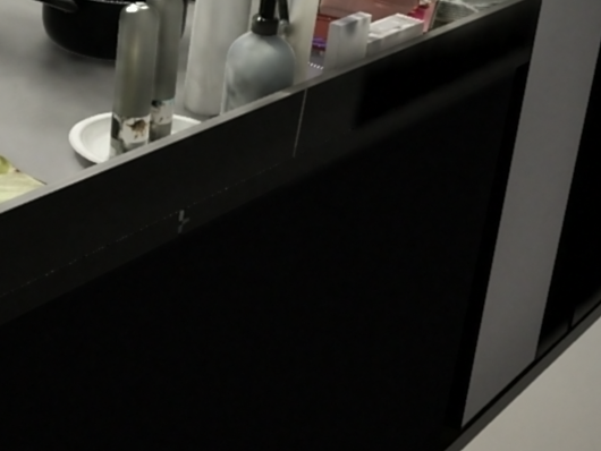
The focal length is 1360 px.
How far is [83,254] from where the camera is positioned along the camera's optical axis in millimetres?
1549

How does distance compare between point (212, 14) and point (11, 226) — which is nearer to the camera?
point (11, 226)

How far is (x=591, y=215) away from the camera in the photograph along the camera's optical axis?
11.022ft

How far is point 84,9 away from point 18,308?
2.583 ft

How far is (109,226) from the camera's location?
5.170 feet

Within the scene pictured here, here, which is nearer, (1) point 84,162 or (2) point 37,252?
(2) point 37,252

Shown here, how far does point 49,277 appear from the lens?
1.508 meters

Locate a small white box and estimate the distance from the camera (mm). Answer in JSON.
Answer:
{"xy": [352, 47], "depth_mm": 2001}

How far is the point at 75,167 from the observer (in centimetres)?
178.1

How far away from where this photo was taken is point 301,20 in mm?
1917

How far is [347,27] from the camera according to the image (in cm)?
196.9

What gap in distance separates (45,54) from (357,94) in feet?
1.729

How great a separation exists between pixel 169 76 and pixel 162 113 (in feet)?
0.178

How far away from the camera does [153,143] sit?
1624 millimetres

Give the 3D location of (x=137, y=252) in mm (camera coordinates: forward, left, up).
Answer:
(1648, 198, -33)

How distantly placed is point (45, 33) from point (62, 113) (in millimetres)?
379

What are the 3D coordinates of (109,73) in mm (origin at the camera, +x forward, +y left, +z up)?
(2137, 303, 242)

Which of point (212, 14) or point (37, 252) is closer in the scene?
point (37, 252)

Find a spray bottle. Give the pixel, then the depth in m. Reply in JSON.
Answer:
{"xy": [252, 68], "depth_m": 1.852}
